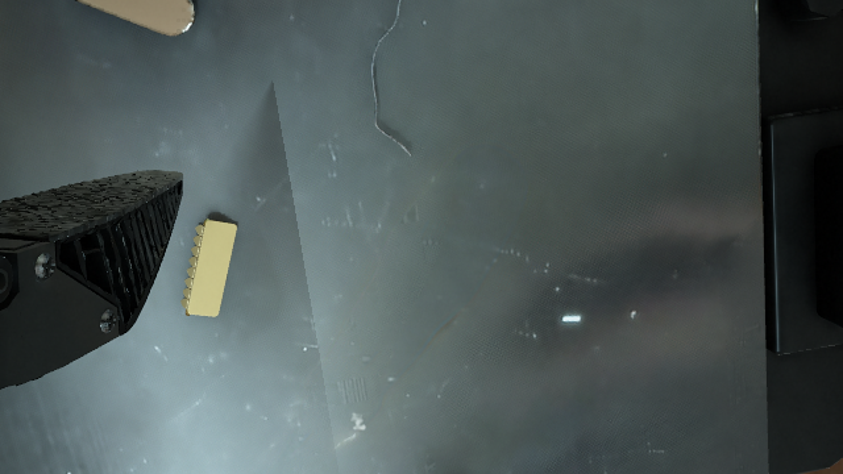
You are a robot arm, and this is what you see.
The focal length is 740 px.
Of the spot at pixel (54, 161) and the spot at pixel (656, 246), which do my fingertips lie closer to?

The spot at pixel (54, 161).

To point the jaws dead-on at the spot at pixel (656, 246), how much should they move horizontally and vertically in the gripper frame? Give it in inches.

5.6 in to the right, 2.6 in down.

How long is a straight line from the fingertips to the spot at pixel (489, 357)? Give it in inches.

6.0 in.

